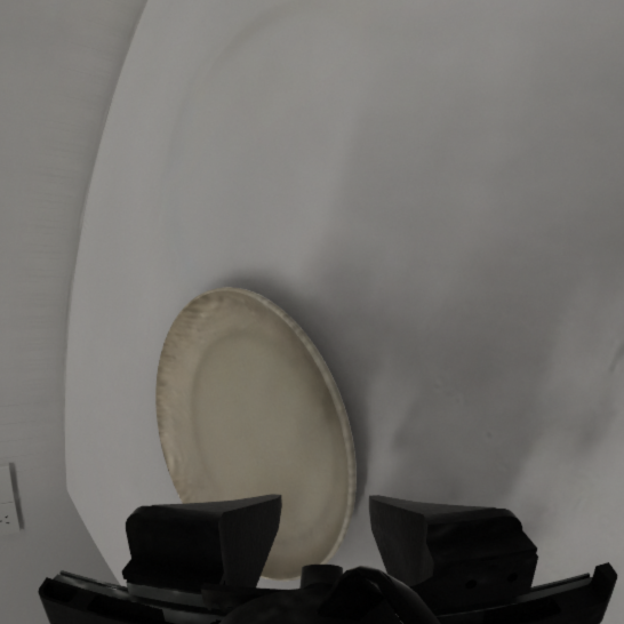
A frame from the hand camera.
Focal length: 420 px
Question: Determine the displacement, expressed in the gripper frame, that brings the fingertips to point (367, 141).
Answer: right: 0.9 inches, up: 6.9 inches and forward: 1.5 inches

Question: Up or down in my own frame, to aim at point (433, 244)?
Answer: up

Question: Could you work out how far sideways the hand has to go to line up with point (192, 289)?
Answer: left: 4.1 inches

Question: Given the gripper's current pointing direction, how far ahead of the fingertips is point (192, 289)?
Answer: 5.6 inches

Question: If I wanted my jaws lined up with point (433, 244), how far would I slide sideways?
Answer: right: 2.0 inches

Question: Along the line the hand is pointing, how far ahead of the fingertips does point (433, 244) lie?
Answer: 0.6 inches

Question: How far is point (192, 289) from the tool's pointing line, up or down, in the wrist camera image?
Answer: up: 3.9 inches

